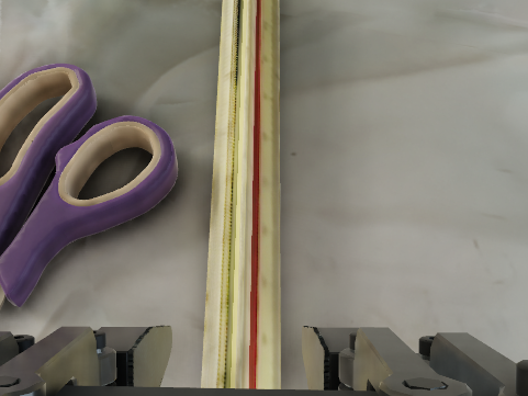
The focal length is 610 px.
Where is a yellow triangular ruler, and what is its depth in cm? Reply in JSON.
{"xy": [246, 266], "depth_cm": 19.6}
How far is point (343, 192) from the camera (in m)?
0.232
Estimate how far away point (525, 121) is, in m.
0.248
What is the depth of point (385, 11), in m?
0.276
